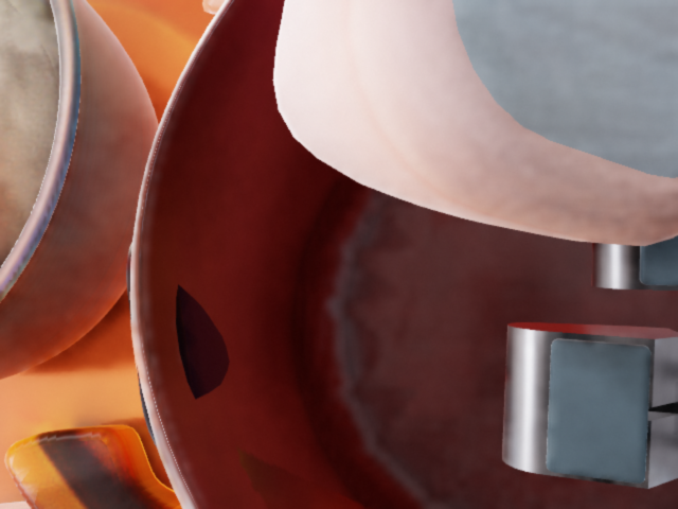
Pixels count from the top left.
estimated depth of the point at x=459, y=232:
320 mm.
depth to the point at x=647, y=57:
106 mm.
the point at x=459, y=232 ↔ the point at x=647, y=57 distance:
216 mm.
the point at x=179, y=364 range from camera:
182 mm.
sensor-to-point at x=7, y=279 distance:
255 mm.
